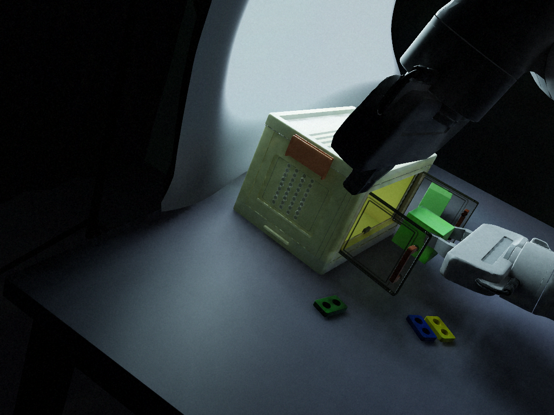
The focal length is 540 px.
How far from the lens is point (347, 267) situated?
0.824 m

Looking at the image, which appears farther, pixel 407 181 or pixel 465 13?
pixel 407 181

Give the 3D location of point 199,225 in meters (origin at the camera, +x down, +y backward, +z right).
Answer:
(0.025, -0.772, -0.112)

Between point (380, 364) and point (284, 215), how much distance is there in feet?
0.838

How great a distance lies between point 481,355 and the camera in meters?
0.754

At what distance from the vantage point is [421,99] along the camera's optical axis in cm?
40.0

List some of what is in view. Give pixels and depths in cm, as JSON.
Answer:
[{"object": "blue block", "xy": [420, 329], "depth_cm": 73.7}, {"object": "green block", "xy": [320, 305], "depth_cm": 69.9}, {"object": "cabinet", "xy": [278, 170], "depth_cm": 78.5}]

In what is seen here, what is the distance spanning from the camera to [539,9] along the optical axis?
1.289 ft

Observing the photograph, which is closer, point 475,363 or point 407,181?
point 475,363

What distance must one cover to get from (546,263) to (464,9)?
42.2 cm

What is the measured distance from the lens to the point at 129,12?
1228mm

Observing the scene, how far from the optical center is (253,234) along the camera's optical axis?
0.804 metres

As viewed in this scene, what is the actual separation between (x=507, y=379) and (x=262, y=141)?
18.68 inches

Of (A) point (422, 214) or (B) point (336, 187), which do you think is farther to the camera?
(A) point (422, 214)

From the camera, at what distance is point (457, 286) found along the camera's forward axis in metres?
0.908

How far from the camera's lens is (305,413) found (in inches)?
21.44

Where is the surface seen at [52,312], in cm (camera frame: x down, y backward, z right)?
(10.5, -53.5, -22.4)

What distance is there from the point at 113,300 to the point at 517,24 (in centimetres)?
46.5
